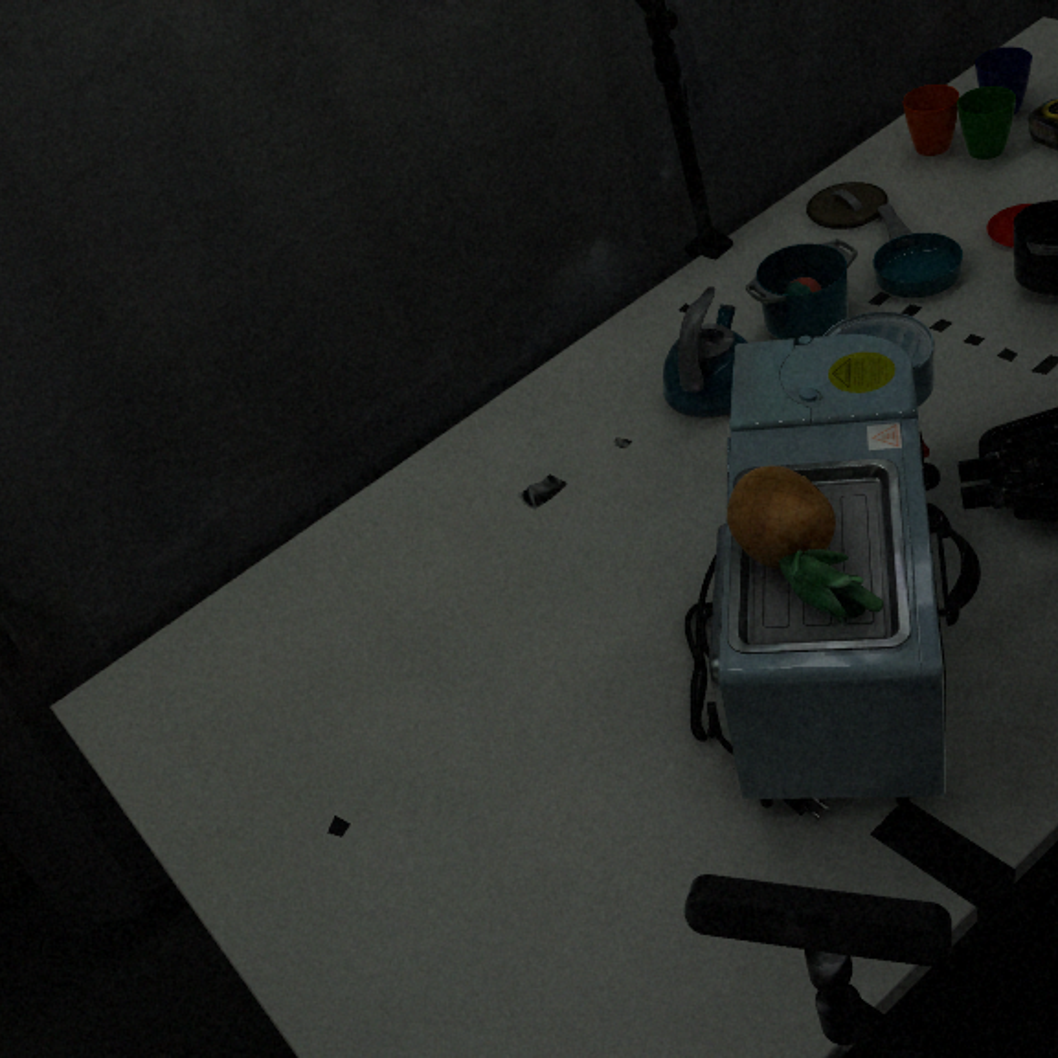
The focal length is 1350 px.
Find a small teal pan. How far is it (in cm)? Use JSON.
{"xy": [930, 256], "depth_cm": 179.0}
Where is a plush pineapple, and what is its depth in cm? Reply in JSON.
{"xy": [770, 496], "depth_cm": 115.4}
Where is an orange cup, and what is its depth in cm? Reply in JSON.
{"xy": [939, 116], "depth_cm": 190.3}
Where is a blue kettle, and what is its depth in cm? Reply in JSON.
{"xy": [700, 382], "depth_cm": 163.8}
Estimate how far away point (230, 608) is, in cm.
163.2
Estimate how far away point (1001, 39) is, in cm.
261.8
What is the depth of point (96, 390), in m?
1.76
